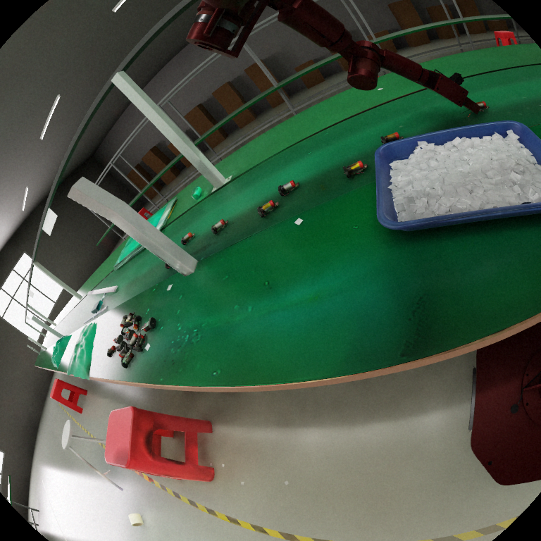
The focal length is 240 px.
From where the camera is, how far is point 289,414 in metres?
0.988

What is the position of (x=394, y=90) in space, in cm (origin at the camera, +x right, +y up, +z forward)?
(44.4, 64.3, 61.1)

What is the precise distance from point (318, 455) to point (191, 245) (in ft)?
3.189

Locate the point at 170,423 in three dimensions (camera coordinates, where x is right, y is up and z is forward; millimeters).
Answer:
(-507, -774, 974)

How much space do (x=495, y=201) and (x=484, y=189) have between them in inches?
1.11

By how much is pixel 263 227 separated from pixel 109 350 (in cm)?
63.6

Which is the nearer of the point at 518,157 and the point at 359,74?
the point at 518,157

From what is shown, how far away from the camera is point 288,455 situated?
2.804 ft

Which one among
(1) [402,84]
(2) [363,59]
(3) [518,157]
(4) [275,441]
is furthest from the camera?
(4) [275,441]

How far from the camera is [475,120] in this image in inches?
13.02

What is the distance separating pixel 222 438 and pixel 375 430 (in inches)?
31.84

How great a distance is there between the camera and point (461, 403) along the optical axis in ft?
1.954

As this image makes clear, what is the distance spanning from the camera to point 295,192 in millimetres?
559

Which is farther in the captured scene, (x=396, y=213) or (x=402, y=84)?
(x=402, y=84)

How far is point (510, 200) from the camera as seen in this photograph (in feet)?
0.665

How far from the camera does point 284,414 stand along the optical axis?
39.47 inches

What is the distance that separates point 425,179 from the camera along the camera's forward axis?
1.043 feet
